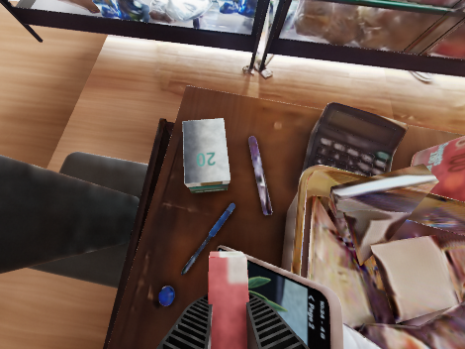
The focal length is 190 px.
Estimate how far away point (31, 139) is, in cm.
113.8
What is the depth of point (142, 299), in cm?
24.7
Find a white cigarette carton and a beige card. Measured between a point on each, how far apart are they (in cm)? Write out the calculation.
White cigarette carton: at (206, 171), depth ≈ 23.6 cm
Beige card: at (409, 280), depth ≈ 17.9 cm
Difference across the image ≈ 21.5 cm
Depth difference = 23.6 − 17.9 = 5.7 cm
Distance = √(difference across the image² + depth difference²) = √(21.5² + 5.7²) = 22.2 cm
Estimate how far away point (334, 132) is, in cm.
29.9
